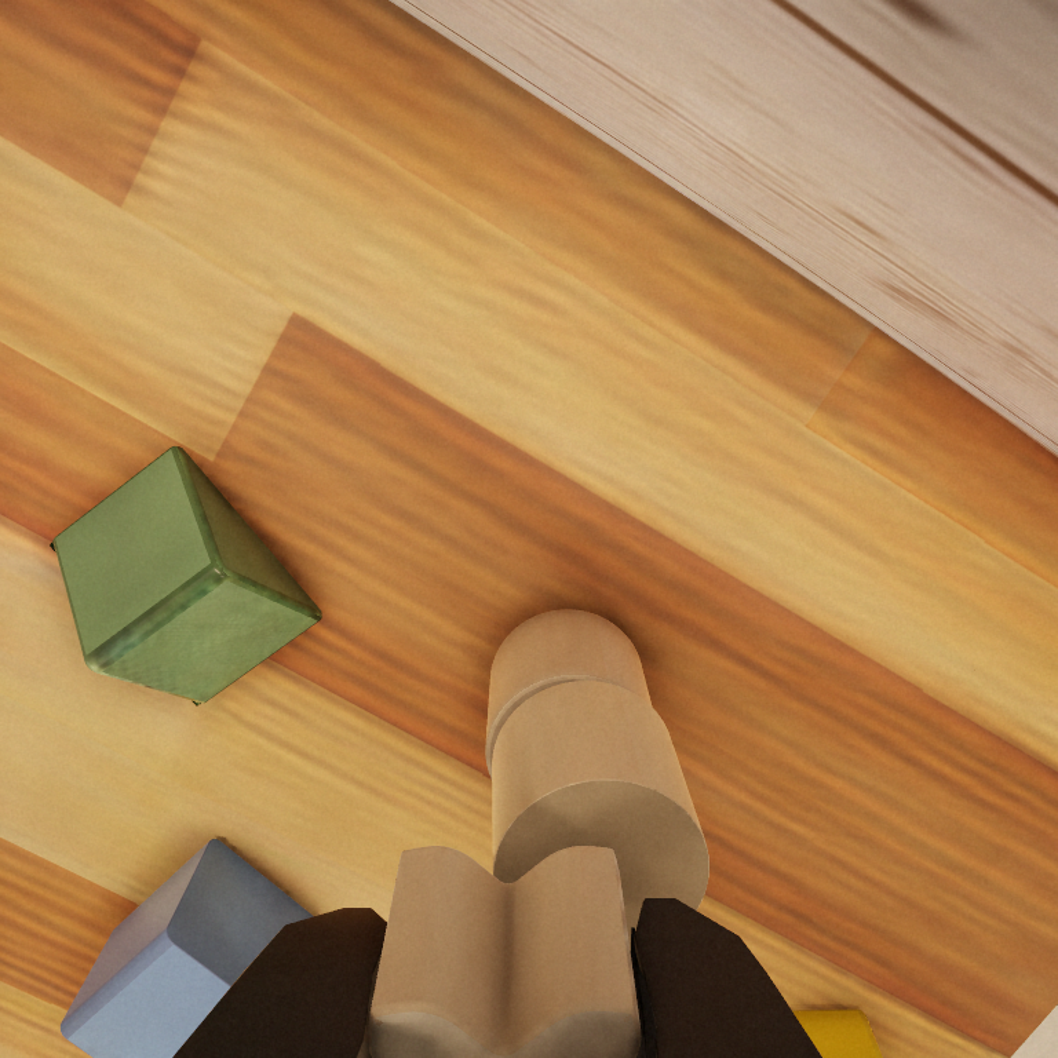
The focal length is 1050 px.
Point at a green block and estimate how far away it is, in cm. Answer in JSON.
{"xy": [171, 621], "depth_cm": 17.3}
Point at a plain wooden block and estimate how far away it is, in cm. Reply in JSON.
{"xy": [524, 675], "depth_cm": 16.9}
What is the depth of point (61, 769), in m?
0.202
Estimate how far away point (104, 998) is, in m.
0.181
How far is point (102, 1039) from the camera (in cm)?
18.4
